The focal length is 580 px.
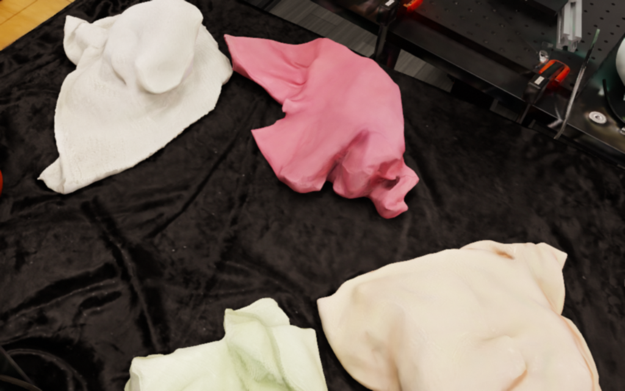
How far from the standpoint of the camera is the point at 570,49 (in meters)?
0.801

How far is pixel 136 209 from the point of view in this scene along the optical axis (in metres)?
0.580

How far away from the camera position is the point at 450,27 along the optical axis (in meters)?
0.811

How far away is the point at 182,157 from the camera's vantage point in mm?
636

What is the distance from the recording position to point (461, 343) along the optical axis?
453mm

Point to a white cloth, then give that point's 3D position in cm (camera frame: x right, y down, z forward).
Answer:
(131, 74), at (-19.4, -12.9, 62.0)

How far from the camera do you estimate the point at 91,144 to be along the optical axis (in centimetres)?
61.3

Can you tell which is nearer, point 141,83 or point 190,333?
point 190,333

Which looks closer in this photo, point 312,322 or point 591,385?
point 591,385

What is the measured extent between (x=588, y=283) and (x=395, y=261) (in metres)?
0.197

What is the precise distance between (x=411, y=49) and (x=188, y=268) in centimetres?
45.8

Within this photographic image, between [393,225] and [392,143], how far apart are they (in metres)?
0.085

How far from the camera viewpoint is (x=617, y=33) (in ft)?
2.757

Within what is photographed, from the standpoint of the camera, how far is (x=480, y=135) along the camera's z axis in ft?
2.288

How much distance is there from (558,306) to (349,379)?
0.683ft

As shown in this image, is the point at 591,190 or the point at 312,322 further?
the point at 591,190

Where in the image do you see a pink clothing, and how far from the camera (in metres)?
(312, 85), 0.671 metres

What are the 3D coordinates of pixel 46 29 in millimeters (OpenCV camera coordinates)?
(-341, -213, 744)

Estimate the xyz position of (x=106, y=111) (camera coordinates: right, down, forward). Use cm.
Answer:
(-22.4, -9.1, 63.1)
